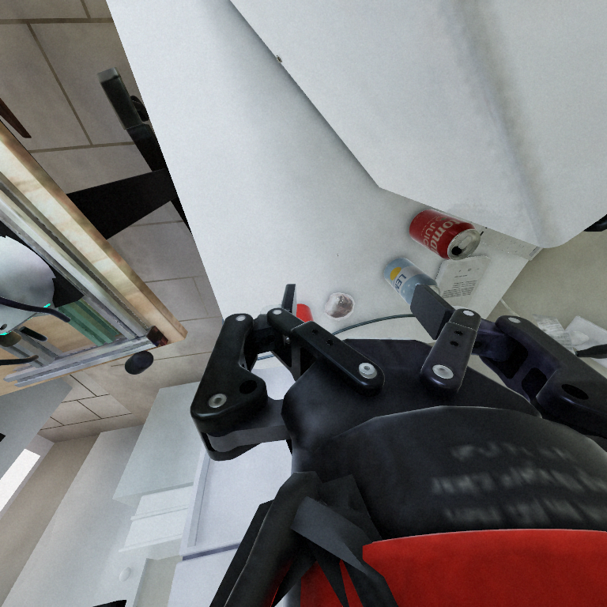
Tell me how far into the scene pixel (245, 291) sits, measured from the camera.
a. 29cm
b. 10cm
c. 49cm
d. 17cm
c.
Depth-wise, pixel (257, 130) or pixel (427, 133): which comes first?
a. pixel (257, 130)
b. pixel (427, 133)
b.
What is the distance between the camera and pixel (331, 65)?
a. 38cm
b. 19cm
b.
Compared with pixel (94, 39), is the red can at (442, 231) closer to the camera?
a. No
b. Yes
b.
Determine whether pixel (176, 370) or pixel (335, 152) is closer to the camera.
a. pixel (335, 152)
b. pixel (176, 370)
a.
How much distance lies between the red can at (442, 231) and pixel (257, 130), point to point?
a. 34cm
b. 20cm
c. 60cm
a.
